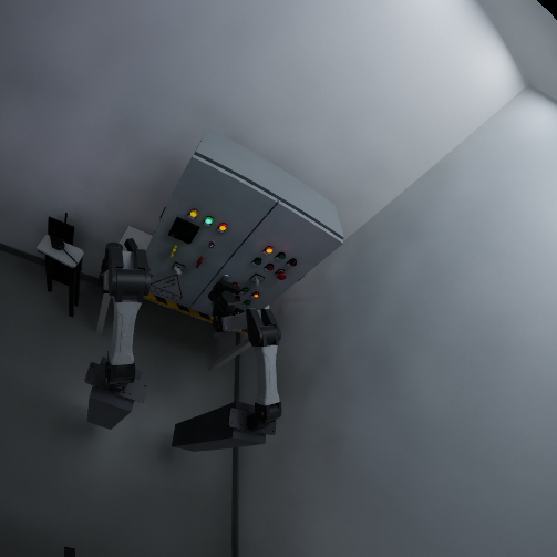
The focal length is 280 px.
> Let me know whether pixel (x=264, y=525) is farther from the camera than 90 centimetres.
Yes
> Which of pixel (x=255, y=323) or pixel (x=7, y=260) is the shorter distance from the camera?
Pixel (x=255, y=323)
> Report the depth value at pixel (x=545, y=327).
64 centimetres
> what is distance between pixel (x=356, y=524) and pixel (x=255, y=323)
101 centimetres
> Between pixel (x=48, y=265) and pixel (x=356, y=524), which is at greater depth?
Pixel (x=48, y=265)
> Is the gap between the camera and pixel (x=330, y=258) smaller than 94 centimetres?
No
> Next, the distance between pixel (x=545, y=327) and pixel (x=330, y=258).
129 centimetres
